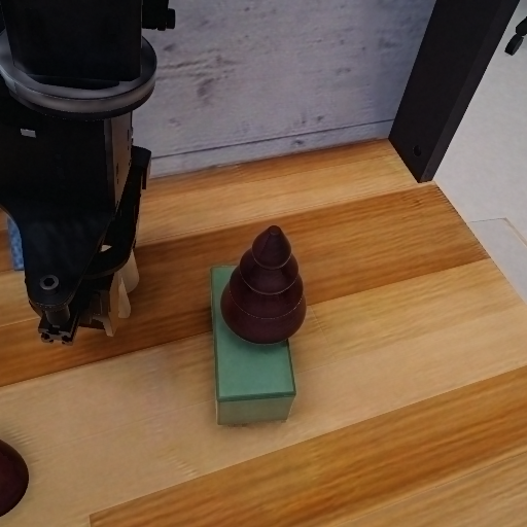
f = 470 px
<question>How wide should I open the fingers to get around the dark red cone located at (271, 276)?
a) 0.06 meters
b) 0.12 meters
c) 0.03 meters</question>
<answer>c)</answer>
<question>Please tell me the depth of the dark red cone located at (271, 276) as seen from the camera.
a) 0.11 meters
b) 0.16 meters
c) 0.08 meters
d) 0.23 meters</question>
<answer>b)</answer>
